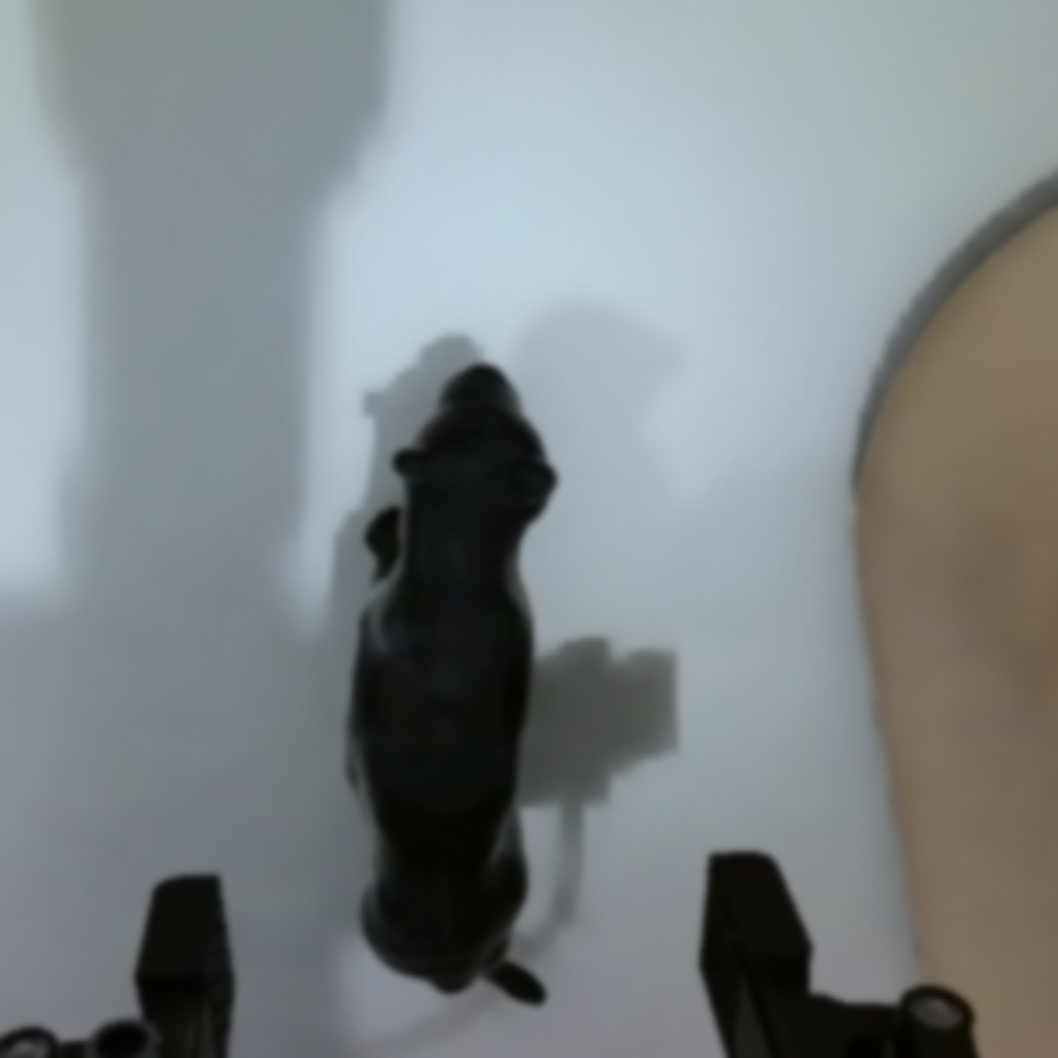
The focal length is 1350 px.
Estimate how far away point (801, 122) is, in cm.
20.1
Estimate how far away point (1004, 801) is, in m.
0.19
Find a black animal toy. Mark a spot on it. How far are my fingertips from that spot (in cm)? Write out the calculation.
Where the fingertips would meet: at (466, 934), depth ≈ 16.8 cm
Black animal toy: at (449, 718), depth ≈ 18.3 cm
Forward = object depth − fingertip depth = 18.3 − 16.8 = 1.5 cm
Right of the fingertips ≈ -0.2 cm
Down from the fingertips ≈ -2.7 cm
Total distance = √(forward² + right² + down²) = √(1.5² + (-0.2)² + (-2.7)²) = 3.1 cm
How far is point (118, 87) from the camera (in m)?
0.20
